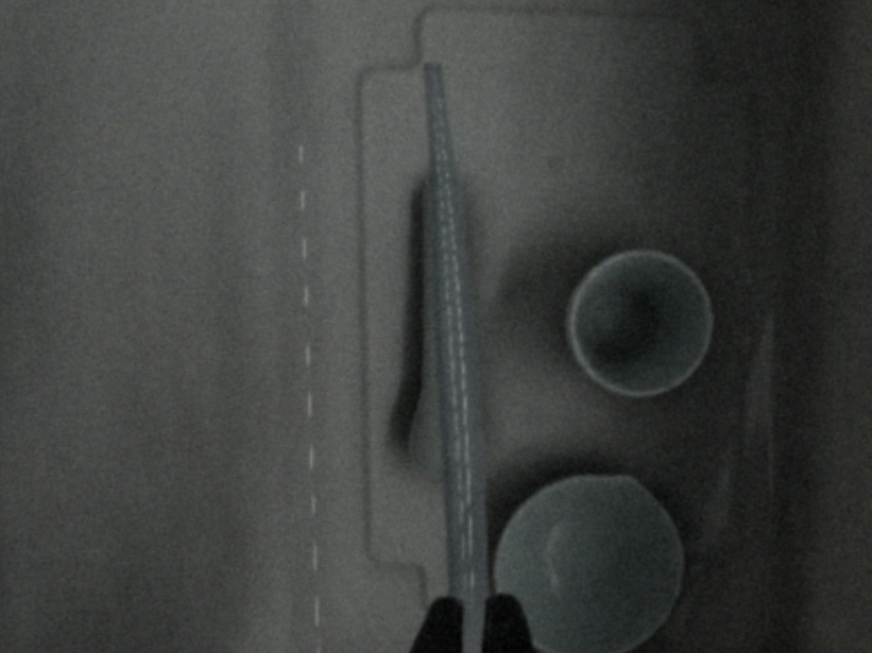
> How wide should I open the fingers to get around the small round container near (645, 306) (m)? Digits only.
0.044
